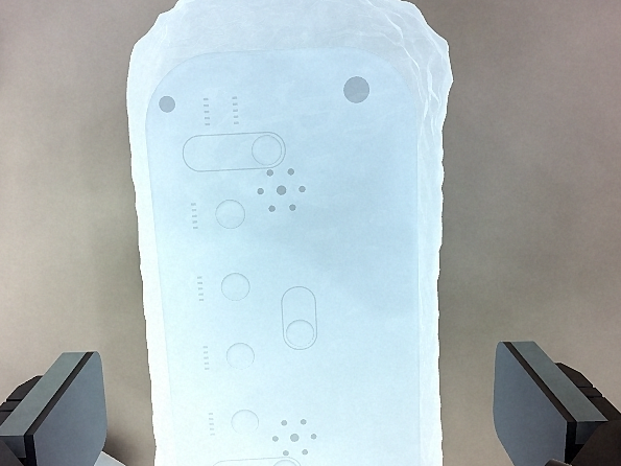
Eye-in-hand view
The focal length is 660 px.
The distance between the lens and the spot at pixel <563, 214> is 219 mm.
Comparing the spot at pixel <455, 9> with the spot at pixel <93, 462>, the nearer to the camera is the spot at pixel <93, 462>.
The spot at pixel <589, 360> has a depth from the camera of 230 mm.
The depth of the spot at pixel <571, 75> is 209 mm.
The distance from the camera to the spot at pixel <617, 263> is 223 mm.
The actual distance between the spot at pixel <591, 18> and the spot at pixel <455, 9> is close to 42 mm.
